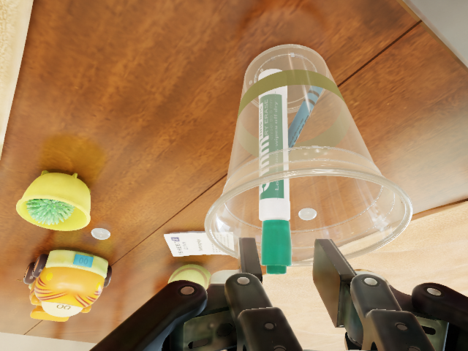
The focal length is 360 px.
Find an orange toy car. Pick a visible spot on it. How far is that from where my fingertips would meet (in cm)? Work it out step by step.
Where the fingertips would meet: at (283, 257), depth: about 16.7 cm
Orange toy car: at (54, 285), depth: about 42.4 cm
Forward = object depth - fingertip depth = 42.4 - 16.7 = 25.7 cm
Right of the fingertips: about -23.5 cm
Down from the fingertips: about 9.2 cm
Distance = sqrt(forward^2 + right^2 + down^2) = sqrt(25.7^2 + (-23.5)^2 + 9.2^2) = 36.0 cm
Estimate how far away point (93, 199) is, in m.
0.36
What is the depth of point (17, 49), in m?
0.21
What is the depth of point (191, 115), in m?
0.26
